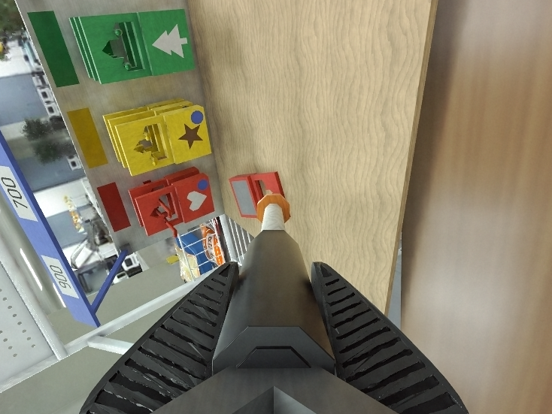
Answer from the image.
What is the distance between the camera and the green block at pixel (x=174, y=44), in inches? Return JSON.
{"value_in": 15.0}

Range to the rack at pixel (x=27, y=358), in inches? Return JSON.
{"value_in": 21.5}

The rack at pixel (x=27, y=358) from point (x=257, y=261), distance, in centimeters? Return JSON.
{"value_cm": 63.7}

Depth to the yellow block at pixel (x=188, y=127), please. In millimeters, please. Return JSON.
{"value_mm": 426}

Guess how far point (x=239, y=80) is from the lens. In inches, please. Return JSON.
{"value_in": 16.6}

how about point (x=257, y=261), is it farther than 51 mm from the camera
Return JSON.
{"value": true}

